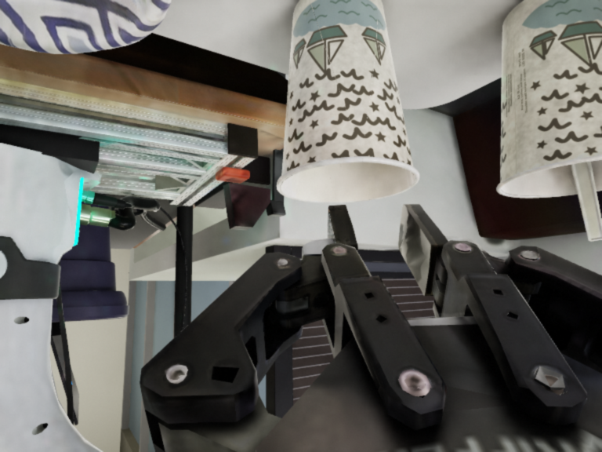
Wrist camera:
Q: Estimate how far from the lens the paper cup located at <371, 145> is.
A: approx. 20.1 centimeters
Q: Depth-wise, which is further back, the cream plastic knife located at <585, 196> or the spot at <384, 394>?
A: the cream plastic knife located at <585, 196>
Q: From the camera, how far is the spot at <412, 434>?
A: approx. 7.1 centimeters
Q: which one closer to camera, the spot at <284, 96> or the spot at <592, 6>?
A: the spot at <592, 6>
Q: Can you tell how far the spot at <275, 431> is from the camera?
A: approx. 7.4 centimeters
